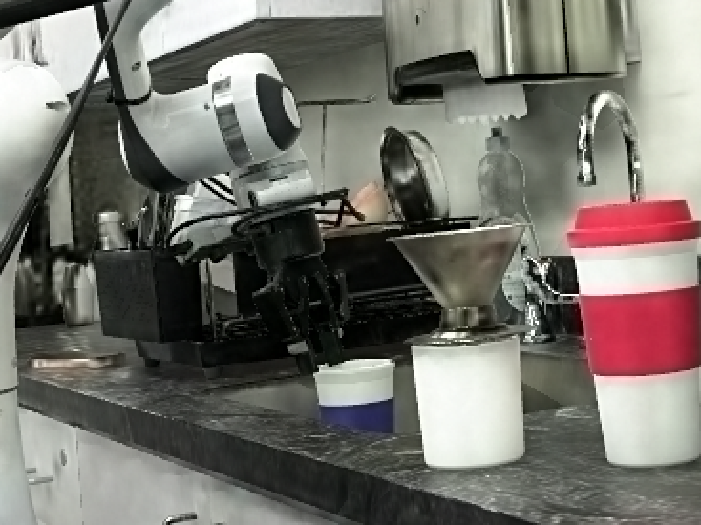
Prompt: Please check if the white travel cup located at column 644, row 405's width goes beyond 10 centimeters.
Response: no

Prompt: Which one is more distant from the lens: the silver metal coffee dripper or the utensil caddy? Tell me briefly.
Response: It would be the utensil caddy.

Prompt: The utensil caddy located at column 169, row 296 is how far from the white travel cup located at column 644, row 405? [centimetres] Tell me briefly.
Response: About 91.8 centimeters apart.

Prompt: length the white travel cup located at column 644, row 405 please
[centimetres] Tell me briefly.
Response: That's around 15.2 centimeters.

